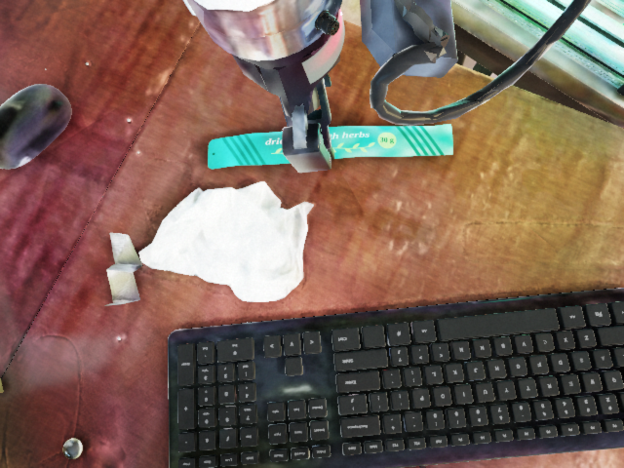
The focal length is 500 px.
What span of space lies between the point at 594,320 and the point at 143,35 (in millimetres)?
554

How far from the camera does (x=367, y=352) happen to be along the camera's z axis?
1.533 feet

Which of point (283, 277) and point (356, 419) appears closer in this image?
point (356, 419)

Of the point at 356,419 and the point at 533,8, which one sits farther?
the point at 533,8

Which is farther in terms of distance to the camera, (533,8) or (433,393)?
(533,8)

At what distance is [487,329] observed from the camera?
46.7cm

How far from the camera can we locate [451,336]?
1.531 feet

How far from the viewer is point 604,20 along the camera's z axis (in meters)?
0.523

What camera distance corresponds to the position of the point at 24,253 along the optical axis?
1.724ft

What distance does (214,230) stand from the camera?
20.12 inches

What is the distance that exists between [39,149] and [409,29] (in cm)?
43.6

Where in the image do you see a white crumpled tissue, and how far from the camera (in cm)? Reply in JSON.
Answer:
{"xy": [223, 230], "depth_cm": 50.9}

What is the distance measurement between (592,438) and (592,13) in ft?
1.379

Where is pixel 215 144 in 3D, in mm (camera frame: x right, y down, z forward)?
(-101, -94, 530)

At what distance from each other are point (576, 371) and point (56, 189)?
0.547 m

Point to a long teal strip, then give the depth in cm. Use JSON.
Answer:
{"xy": [423, 137], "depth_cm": 51.7}

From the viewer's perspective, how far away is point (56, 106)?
20.83 inches

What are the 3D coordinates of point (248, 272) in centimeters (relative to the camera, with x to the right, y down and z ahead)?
(-6.3, 3.8, 49.6)

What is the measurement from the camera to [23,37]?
579mm
